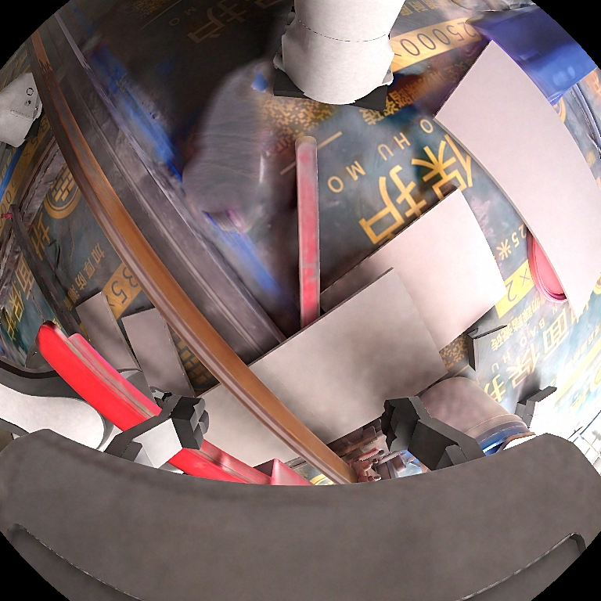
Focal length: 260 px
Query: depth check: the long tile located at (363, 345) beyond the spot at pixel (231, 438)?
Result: no
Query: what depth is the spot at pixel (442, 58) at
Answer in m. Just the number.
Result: 0.277
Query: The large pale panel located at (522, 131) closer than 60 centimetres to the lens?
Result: yes
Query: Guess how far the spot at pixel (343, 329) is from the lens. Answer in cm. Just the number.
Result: 37.0
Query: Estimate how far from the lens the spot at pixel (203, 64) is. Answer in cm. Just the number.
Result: 29.5
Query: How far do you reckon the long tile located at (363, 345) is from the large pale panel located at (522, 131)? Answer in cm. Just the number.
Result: 50.5
